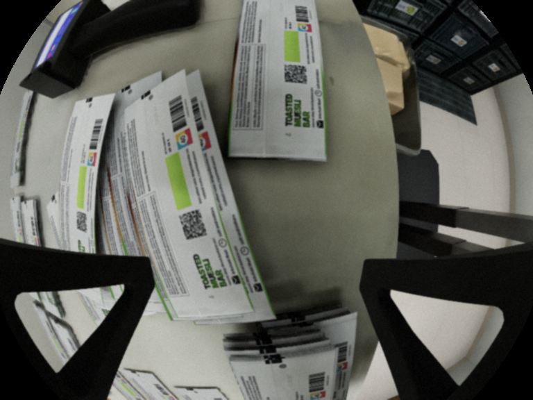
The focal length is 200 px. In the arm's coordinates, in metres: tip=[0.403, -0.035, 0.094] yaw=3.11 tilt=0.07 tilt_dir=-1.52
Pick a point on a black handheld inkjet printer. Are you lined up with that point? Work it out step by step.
Black handheld inkjet printer: pixel (146, 22)
Going straight down, the gripper lands at: (261, 231)
Offset right in the image ≈ -0.122 m
Offset up in the image ≈ 0.217 m
Image right, in the arm's axes = (cos(yaw), sin(yaw)) = (cos(3.11), sin(3.11)) = (-1.000, 0.032)
Image up, in the arm's axes = (-sin(yaw), cos(yaw)) = (-0.032, -1.000)
Move = offset right × image right + offset up × image up = -0.122 × (-1.000, 0.032) + 0.217 × (-0.032, -1.000) = (0.115, -0.221) m
New position = tip + move = (0.403, -0.035) + (0.115, -0.221) = (0.518, -0.256) m
Distance to move = √(0.115² + (-0.221)²) = 0.249 m
Lined up (within 0.02 m)? 0.249 ≥ 0.02, so no
